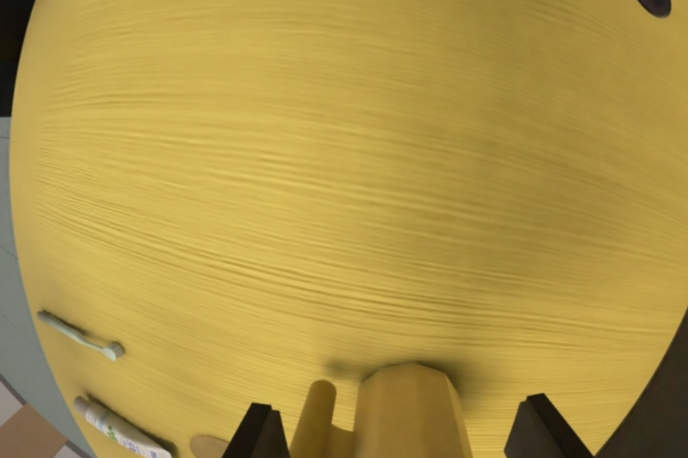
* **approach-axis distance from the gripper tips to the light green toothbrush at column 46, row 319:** 0.13 m
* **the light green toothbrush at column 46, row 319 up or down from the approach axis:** down
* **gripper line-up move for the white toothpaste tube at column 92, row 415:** 0.38 m to the left, 0.21 m down
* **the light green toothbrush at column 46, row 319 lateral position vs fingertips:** 0.41 m to the left
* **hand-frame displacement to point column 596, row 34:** 0.15 m to the right, 0.19 m up, 0.10 m forward
